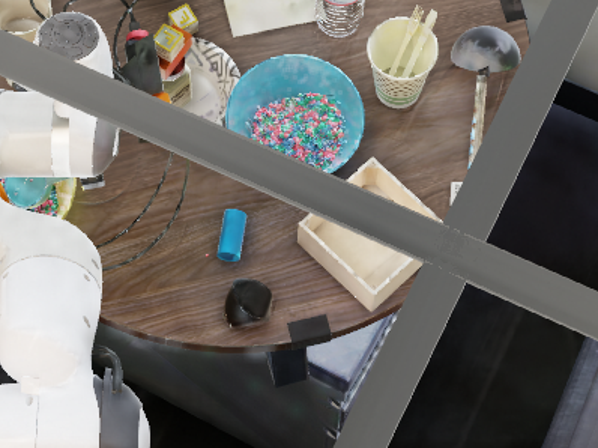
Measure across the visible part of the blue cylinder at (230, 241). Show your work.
Physical span ≈ 6.7 cm
Edges: (227, 261), (236, 209)
Span in the image = √((236 − 227)² + (261 − 209)²) = 53 px
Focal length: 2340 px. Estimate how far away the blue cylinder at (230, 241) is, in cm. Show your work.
Depth = focal length × physical span / span in the image = 2340 × 6.7 / 53 = 295.8 cm
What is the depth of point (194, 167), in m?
3.003
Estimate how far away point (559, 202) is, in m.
4.068
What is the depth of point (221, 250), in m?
2.928
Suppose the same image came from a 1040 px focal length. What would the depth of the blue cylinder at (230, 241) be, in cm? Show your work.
Depth = focal length × physical span / span in the image = 1040 × 6.7 / 53 = 131.5 cm
